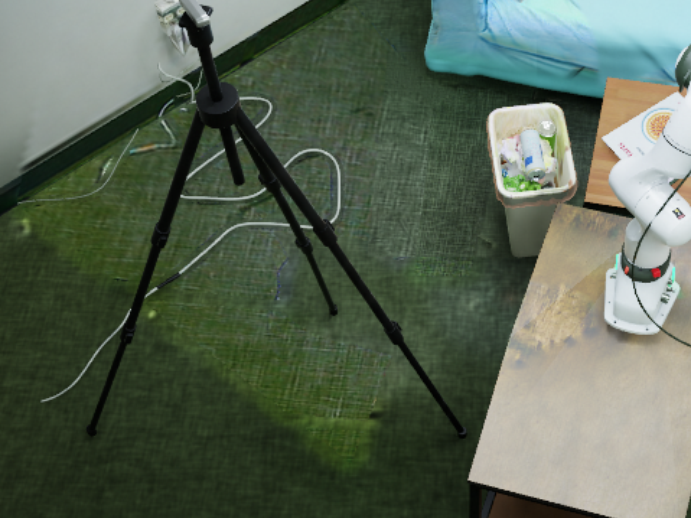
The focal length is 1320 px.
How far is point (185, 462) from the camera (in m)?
3.75
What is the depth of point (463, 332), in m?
3.96
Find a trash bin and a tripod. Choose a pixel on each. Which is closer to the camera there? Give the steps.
Trash bin: at (534, 224), depth ≈ 394.3 cm
Tripod: at (218, 108), depth ≈ 277.4 cm
Comparison: 277.4 < 394.3
Closer: tripod
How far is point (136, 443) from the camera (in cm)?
379.0
